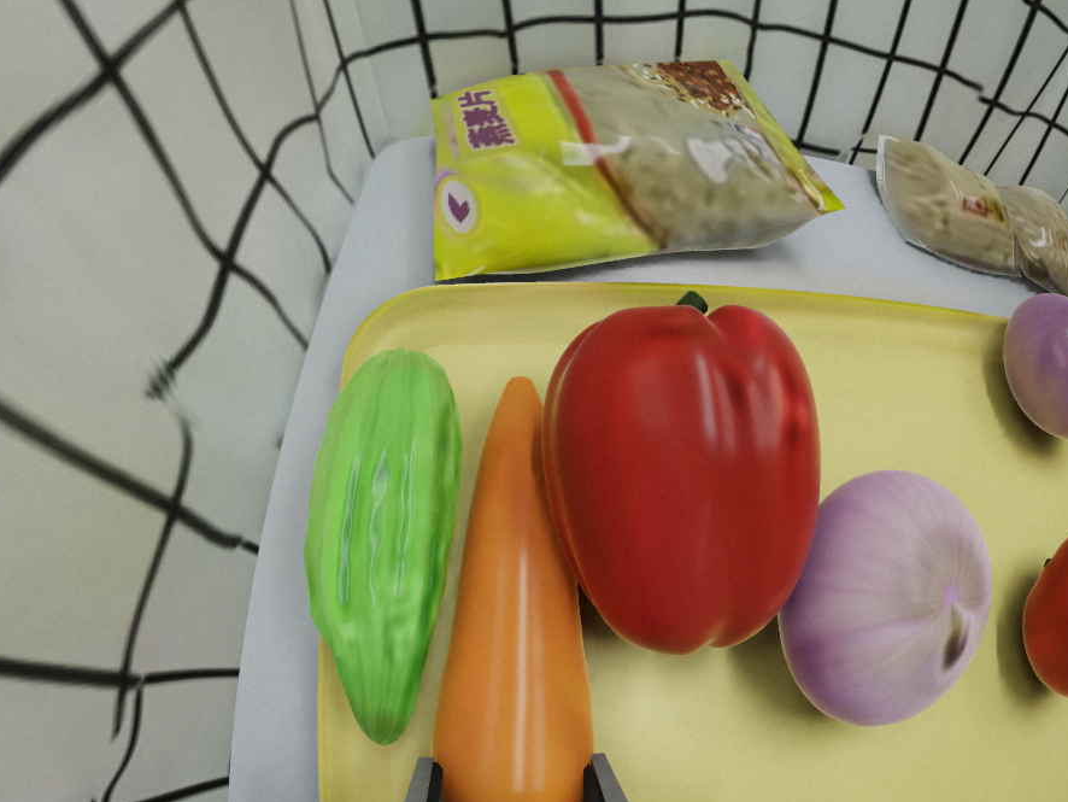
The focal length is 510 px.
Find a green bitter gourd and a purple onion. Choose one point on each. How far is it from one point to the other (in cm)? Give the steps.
Green bitter gourd: at (377, 647), depth ≈ 12.3 cm
Purple onion: at (875, 603), depth ≈ 9.7 cm
Difference across the image ≈ 12.8 cm
Depth difference = 12.3 - 9.7 = 2.6 cm
Distance = √(difference across the image² + depth difference²) = √(12.8² + 2.6²) = 13.1 cm
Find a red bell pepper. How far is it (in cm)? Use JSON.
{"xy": [705, 454], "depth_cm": 10.1}
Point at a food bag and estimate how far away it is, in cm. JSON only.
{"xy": [555, 136], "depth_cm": 19.7}
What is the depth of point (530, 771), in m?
0.105
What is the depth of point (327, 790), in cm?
12.9
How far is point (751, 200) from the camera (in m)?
0.195
